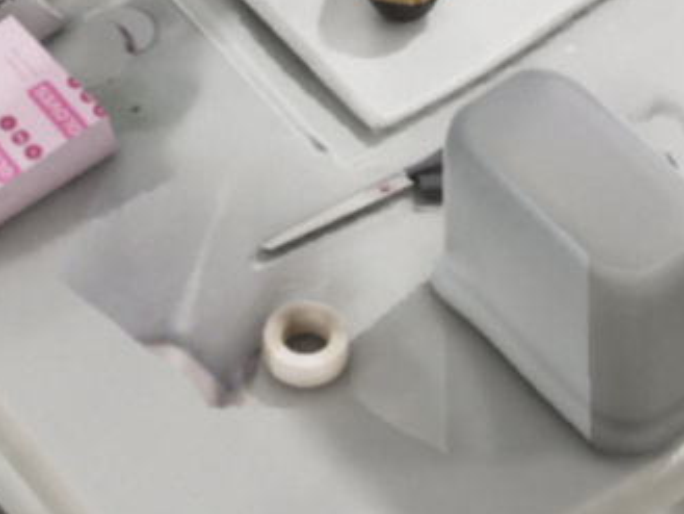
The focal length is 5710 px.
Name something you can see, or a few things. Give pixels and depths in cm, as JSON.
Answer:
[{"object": "grey container", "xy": [618, 327], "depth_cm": 404.4}]

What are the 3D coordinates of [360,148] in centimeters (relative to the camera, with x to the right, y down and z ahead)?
(1.4, -8.2, 431.4)

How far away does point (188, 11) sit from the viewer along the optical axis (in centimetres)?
439.8

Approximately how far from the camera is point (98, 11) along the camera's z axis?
4398 millimetres

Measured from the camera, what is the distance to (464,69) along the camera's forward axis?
14.289ft

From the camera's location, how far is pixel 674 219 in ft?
13.32

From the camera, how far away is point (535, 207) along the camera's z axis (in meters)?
4.07

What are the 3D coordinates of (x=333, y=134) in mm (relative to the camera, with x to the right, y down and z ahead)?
(-6, -93, 4323)

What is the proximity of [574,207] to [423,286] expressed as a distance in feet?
0.67

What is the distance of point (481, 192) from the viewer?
410.0 centimetres

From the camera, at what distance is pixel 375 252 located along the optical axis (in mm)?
4253

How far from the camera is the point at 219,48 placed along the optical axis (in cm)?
437.5

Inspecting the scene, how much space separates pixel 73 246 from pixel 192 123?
145mm

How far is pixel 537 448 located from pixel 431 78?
0.35 metres
